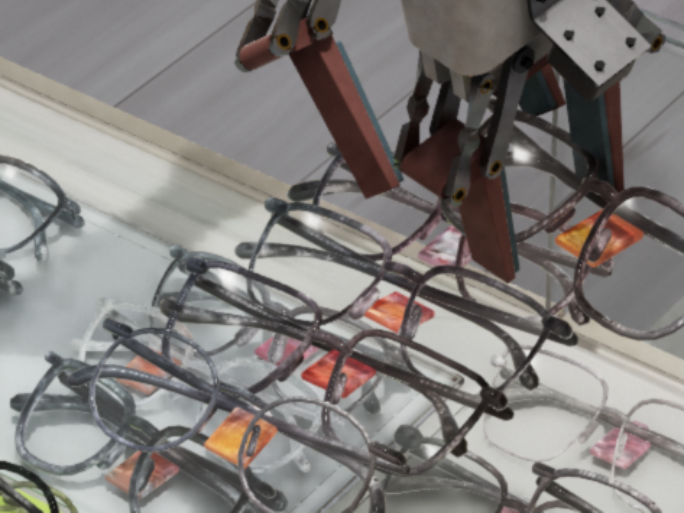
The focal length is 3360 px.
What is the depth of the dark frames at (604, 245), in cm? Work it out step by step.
True size: about 5.0 cm
Opposite edges: (574, 292), (644, 186)
Size in the image = sqrt((644 - 574)^2 + (292 - 186)^2) = 127 px
Depth = focal length * true size / size in the image = 3360 * 5.0 / 127 = 132.3 cm
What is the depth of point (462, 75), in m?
1.210
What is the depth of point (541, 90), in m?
1.341
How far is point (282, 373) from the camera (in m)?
1.341
